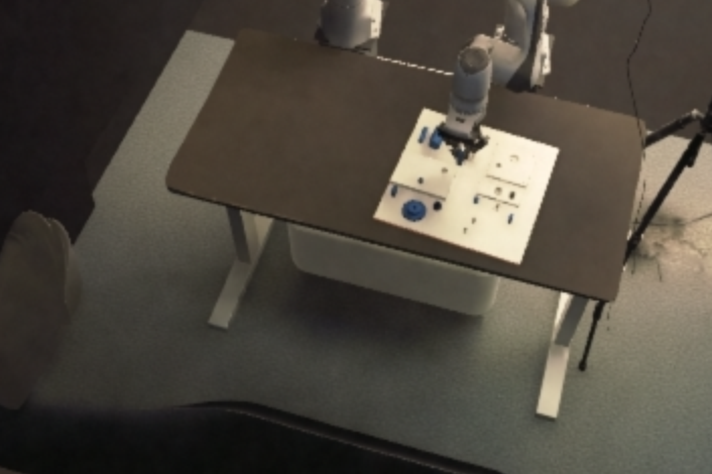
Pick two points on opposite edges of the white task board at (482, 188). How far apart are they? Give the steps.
Physical size ≈ 38.1 cm
Endpoints: (399, 162), (540, 207)
Size in the image = √((540 - 399)² + (207 - 162)²) = 148 px
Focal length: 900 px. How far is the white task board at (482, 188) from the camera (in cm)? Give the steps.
Distance from the camera = focal length × physical size / size in the image = 900 × 38.1 / 148 = 231.7 cm
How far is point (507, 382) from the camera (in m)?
2.96
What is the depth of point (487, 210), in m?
2.29
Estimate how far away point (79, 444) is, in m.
2.81
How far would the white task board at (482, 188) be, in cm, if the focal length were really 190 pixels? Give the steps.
Distance from the camera = focal length × physical size / size in the image = 190 × 38.1 / 148 = 48.9 cm
